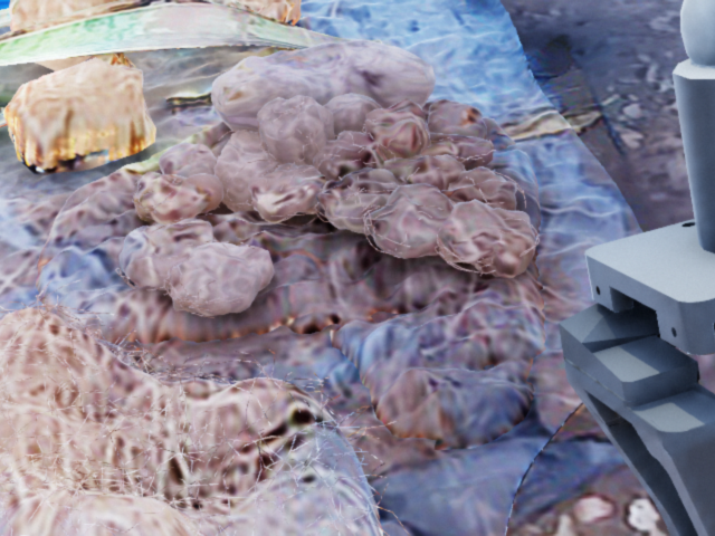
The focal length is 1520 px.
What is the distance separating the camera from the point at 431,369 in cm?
54.5

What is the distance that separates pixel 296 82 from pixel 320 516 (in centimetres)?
23.8

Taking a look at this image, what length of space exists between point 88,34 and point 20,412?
1.039 ft

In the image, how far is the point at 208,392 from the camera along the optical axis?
19.23 inches

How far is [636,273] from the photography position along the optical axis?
1.244 ft

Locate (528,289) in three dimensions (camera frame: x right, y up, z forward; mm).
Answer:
(66, -8, 582)

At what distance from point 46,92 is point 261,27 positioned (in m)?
0.122

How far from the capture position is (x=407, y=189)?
0.608m

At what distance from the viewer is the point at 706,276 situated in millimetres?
365

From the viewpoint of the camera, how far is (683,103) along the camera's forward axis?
1.237 ft

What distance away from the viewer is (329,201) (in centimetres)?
60.8

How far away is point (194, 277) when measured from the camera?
58.0 centimetres

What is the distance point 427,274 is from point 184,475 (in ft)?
0.494

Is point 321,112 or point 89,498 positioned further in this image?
point 321,112

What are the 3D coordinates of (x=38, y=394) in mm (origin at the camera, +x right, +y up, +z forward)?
(-99, -39, 474)

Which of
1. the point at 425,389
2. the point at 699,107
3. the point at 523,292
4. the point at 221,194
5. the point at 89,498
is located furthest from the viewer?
the point at 221,194

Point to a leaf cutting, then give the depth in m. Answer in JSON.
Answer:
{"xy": [94, 27], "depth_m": 0.743}

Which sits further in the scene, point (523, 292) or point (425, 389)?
point (523, 292)
